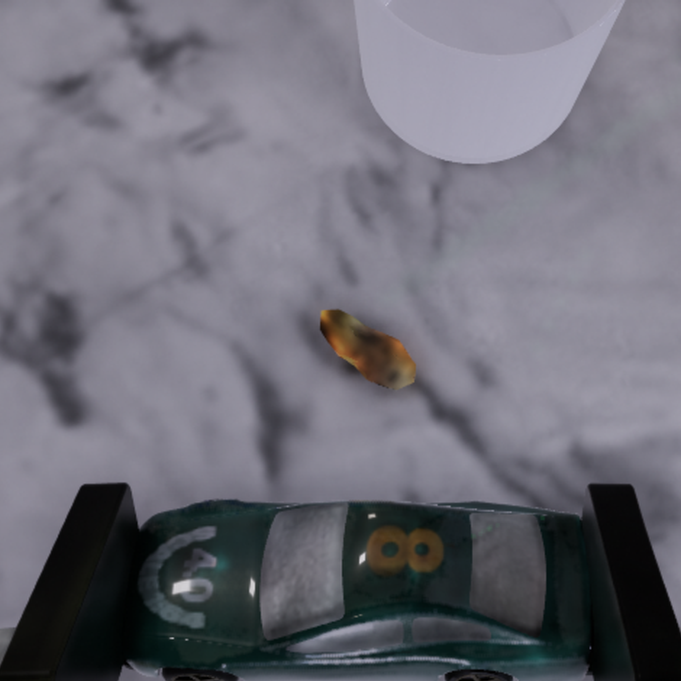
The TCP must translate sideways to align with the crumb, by 0.001 meters to the right.
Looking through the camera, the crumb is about 0.188 meters away.
